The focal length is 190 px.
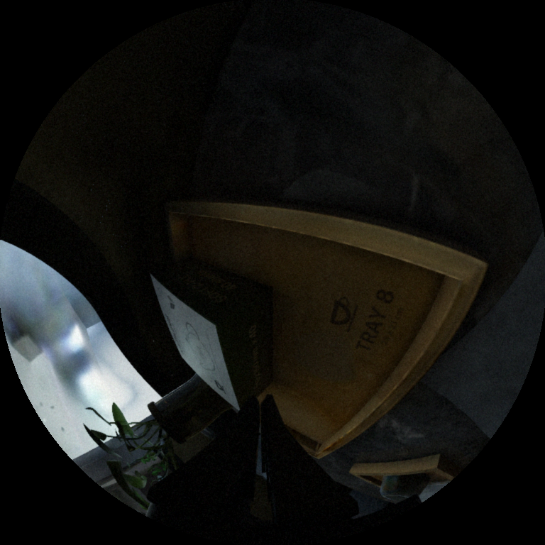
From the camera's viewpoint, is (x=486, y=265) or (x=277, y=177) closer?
(x=486, y=265)

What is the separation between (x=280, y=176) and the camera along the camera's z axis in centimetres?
9.7

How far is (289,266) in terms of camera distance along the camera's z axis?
108mm

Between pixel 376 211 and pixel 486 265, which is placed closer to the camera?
pixel 486 265

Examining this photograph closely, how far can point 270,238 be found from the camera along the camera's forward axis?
0.110 meters

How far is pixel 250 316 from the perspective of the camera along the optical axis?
4.33 inches

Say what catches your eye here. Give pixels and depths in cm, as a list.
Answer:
- potted green plant (181,417): 14.5 cm
- small wooden tray (357,469): 13.8 cm
- large wooden tray (367,338): 9.2 cm

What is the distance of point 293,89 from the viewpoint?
0.069m

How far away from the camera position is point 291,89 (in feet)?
0.228

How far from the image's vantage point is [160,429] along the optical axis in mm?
150

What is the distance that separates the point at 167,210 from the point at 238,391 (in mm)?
161

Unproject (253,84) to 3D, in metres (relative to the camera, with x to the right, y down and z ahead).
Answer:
(-0.012, -0.122, 0.079)

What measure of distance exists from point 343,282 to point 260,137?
9.6cm

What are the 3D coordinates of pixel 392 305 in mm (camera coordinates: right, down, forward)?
(58, 16, 78)

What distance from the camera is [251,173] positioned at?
10.8 cm

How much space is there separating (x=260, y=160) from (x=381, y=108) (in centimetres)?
7.4

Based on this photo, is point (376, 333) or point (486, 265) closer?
point (486, 265)

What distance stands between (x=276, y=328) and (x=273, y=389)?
9.5cm
